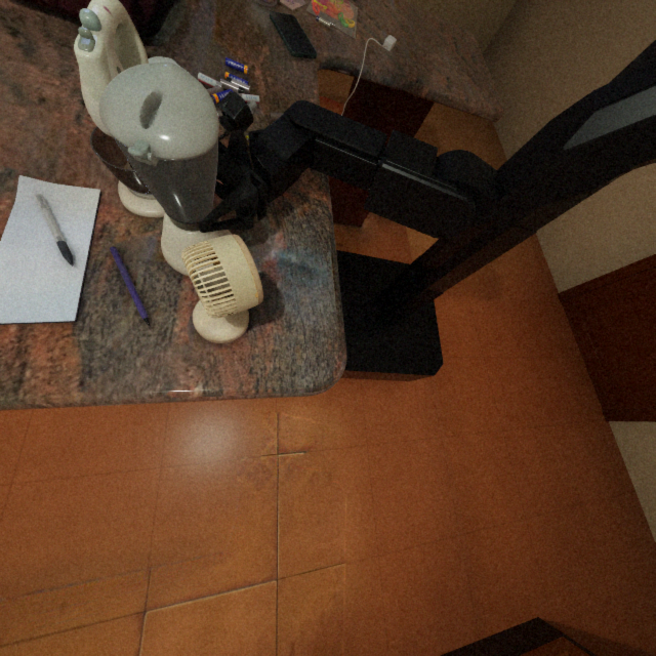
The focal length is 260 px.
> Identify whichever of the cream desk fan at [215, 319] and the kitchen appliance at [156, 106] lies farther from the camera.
The cream desk fan
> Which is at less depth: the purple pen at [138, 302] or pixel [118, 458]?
The purple pen at [138, 302]
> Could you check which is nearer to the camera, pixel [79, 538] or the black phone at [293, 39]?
The black phone at [293, 39]
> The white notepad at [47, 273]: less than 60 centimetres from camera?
Yes
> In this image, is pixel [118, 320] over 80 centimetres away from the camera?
No
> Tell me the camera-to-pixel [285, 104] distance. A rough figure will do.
Approx. 60 centimetres
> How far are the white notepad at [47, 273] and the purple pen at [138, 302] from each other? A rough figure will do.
Approx. 12 centimetres
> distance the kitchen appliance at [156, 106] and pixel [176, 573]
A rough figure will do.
Approx. 134 centimetres
